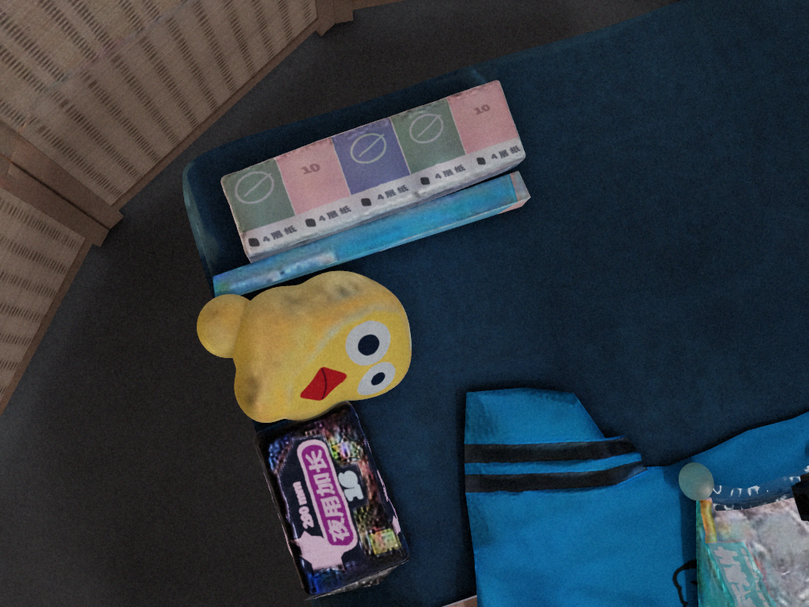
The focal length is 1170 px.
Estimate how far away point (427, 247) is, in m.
1.083
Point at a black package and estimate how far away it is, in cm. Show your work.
Position in the image: (344, 507)
Edge pixels: (279, 519), (384, 485)
Size in the image = √((384 - 279)² + (519 - 485)²) = 110 px
Real size ≈ 9.6 cm
Distance from the camera = focal length · real size / size in the image = 1170 · 9.6 / 110 = 102.1 cm
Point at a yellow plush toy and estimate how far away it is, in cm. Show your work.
Position in the image: (311, 358)
Edge pixels: (234, 364), (409, 325)
Size in the image = √((409 - 234)² + (364 - 325)²) = 179 px
Real size ≈ 15.2 cm
Distance from the camera = focal length · real size / size in the image = 1170 · 15.2 / 179 = 99.4 cm
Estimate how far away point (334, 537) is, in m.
1.016
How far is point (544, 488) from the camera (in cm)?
105.0
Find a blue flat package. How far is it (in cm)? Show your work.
Position in the image: (396, 226)
Edge pixels: (214, 294), (525, 186)
Size in the image = √((525 - 214)² + (294 - 186)²) = 329 px
Real size ≈ 29.2 cm
Distance from the camera = focal length · real size / size in the image = 1170 · 29.2 / 329 = 103.8 cm
